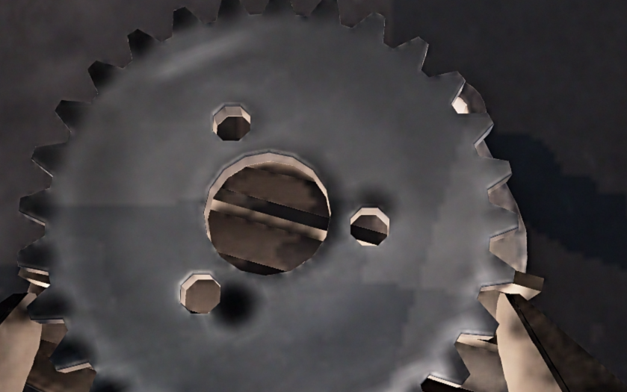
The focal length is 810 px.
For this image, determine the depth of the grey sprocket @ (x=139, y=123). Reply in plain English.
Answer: Looks like 106 millimeters.
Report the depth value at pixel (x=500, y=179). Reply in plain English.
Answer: Pixel (x=500, y=179) sits about 103 millimeters away.
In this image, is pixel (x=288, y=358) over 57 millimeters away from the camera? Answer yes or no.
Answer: Yes.
